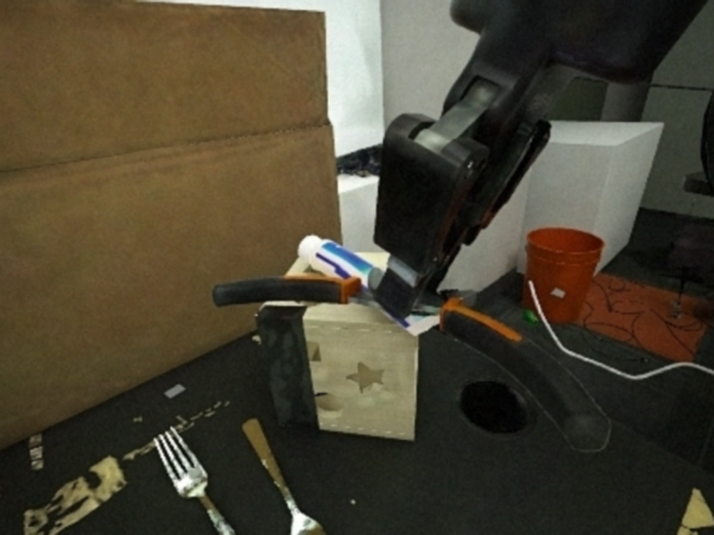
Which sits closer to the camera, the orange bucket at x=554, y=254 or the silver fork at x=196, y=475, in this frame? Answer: silver fork
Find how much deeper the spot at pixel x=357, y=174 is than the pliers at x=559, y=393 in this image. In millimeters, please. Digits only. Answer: 1222
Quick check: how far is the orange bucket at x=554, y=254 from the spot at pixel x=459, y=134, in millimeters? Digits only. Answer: 1655
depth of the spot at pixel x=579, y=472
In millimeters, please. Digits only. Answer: 317
